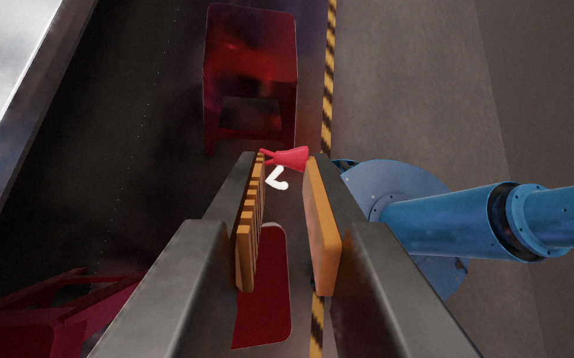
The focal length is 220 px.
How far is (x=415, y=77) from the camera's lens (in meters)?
1.356

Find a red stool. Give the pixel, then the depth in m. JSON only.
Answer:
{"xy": [265, 61], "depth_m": 0.658}

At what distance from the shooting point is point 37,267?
0.818 meters

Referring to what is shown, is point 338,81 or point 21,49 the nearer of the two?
point 21,49

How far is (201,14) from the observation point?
1219 millimetres

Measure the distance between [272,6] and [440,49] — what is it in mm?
1138

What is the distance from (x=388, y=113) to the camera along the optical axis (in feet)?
4.107

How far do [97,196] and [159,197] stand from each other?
237 millimetres

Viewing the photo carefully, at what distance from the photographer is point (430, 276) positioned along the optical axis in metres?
0.769

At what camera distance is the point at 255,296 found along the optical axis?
0.495m

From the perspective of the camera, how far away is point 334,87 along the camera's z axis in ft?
4.062

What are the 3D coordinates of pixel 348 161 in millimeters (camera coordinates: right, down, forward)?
(259, -75, 922)

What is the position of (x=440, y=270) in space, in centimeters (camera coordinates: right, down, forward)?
(54.4, 32.5, 78.0)

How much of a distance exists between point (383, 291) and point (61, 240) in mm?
1222

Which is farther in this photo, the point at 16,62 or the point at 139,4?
the point at 139,4

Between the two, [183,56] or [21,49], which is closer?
[21,49]

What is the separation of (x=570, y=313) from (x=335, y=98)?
1.623 meters

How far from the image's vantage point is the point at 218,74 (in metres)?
0.621
